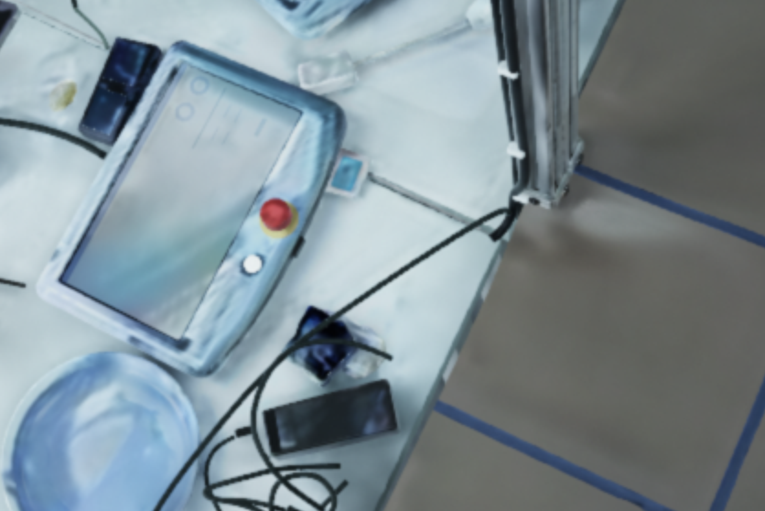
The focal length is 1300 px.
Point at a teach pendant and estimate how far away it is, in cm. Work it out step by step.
Position in the image: (169, 224)
Edge pixels: (126, 342), (275, 77)
Span in pixels = √((275 - 126)² + (342 - 77)²) = 304 px
Actual span ≈ 30.2 cm
Distance from the camera = focal length × actual span / span in pixels = 1300 × 30.2 / 304 = 129.1 cm
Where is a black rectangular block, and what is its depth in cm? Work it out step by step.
Position in the image: (328, 416)
Edge pixels: (265, 434), (395, 405)
Span in pixels = √((395 - 265)² + (434 - 405)²) = 133 px
Actual span ≈ 12.2 cm
Distance from the camera = focal length × actual span / span in pixels = 1300 × 12.2 / 133 = 119.2 cm
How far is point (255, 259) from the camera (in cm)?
123.9
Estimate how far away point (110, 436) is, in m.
1.24
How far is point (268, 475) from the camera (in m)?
1.20
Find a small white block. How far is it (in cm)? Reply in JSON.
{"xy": [321, 76], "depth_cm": 130.7}
